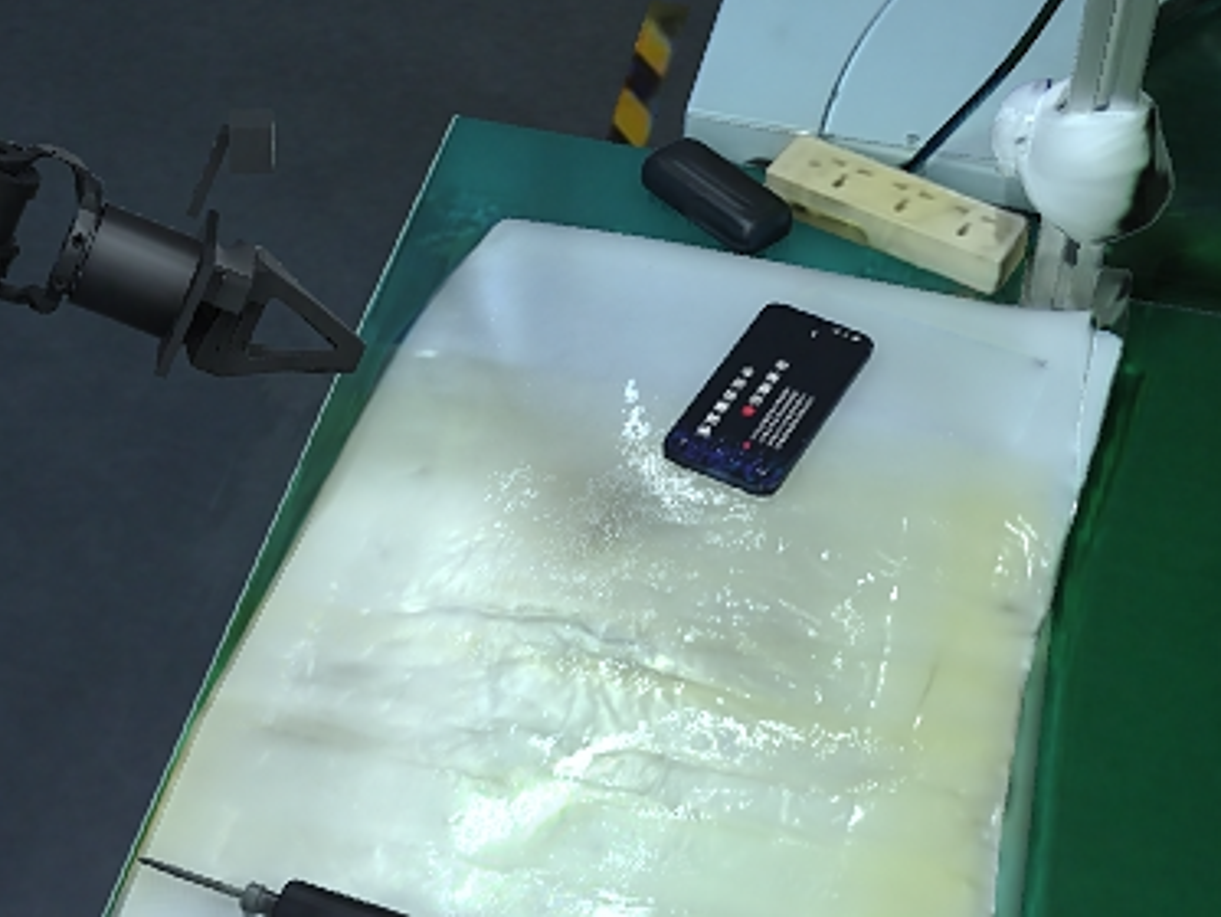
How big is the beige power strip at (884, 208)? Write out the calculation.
Real size ≈ 17.6 cm
Edges: (769, 165), (1020, 260)
Size in the image = sqrt((1020 - 769)^2 + (260 - 165)^2) = 268 px
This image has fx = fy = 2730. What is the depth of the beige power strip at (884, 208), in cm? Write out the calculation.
Distance from the camera = focal length * real size / size in the image = 2730 * 17.6 / 268 = 179.3 cm
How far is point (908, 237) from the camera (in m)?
1.761
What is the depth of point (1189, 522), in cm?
164.3
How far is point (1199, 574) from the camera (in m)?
1.611
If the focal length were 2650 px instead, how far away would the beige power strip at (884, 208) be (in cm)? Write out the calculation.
Distance from the camera = focal length * real size / size in the image = 2650 * 17.6 / 268 = 174.0 cm
